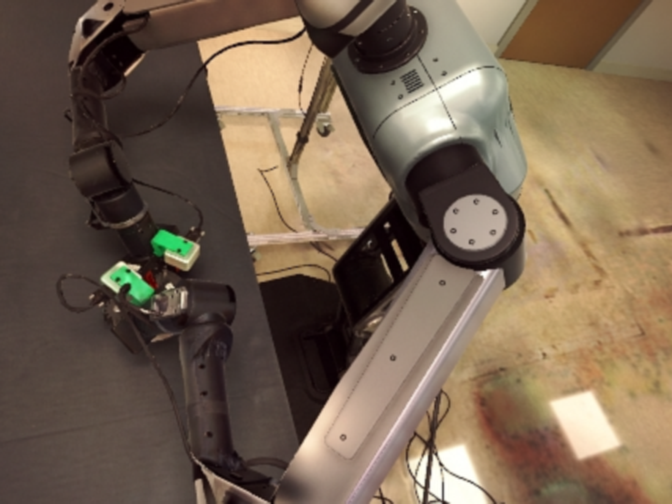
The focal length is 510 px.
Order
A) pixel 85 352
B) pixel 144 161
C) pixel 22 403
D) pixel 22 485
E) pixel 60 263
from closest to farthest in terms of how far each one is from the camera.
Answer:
pixel 22 485
pixel 22 403
pixel 85 352
pixel 60 263
pixel 144 161

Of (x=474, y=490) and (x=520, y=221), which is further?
(x=474, y=490)

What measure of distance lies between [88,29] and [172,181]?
11.94 inches

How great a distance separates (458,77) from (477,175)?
109 mm

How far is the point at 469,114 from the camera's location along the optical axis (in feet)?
1.757

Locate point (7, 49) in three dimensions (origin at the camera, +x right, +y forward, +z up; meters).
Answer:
(-0.680, 1.033, 0.418)

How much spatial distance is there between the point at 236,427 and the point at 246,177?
163.5cm

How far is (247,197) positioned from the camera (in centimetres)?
220.3

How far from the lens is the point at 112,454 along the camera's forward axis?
692 mm

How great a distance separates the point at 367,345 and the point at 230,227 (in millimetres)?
552

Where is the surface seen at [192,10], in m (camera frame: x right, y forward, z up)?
(-0.217, 0.763, 0.366)

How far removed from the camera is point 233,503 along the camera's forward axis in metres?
0.483

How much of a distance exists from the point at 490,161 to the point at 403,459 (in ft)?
4.803

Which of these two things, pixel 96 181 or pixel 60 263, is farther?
pixel 60 263

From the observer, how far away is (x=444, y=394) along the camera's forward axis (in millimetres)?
1983

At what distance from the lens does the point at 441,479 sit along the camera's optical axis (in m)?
1.784

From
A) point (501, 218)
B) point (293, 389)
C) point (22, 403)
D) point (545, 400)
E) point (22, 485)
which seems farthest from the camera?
point (545, 400)

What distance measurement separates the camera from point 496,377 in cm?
211.5

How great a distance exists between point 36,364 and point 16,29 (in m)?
0.774

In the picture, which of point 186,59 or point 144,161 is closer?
point 144,161

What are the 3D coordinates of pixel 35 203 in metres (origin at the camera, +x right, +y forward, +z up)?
(-0.518, 0.862, 0.083)

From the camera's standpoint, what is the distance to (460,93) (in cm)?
52.8

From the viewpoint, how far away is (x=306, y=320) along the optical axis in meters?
1.589
